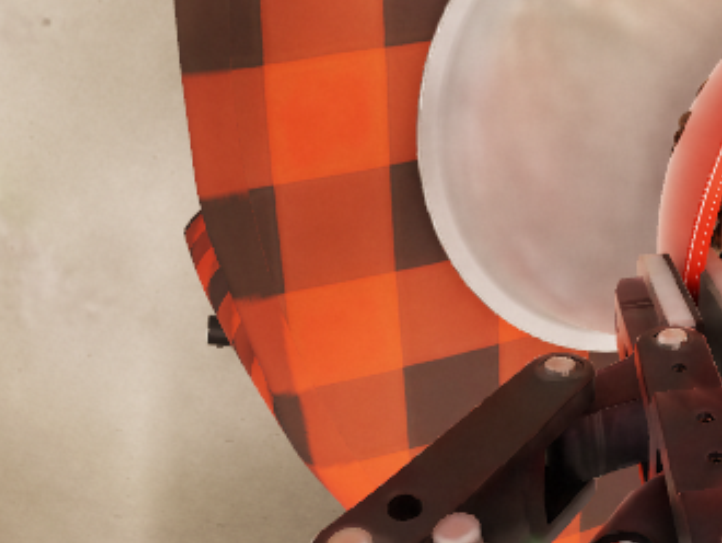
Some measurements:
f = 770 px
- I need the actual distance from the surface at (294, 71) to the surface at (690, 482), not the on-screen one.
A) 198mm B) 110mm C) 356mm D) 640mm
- A) 198mm
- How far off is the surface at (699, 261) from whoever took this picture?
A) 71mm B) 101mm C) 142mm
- C) 142mm
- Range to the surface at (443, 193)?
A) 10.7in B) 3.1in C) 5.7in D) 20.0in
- A) 10.7in
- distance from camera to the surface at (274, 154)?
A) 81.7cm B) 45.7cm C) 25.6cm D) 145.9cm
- C) 25.6cm
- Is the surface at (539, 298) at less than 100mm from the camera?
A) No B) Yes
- A) No
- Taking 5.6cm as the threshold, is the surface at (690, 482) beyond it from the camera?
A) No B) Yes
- B) Yes
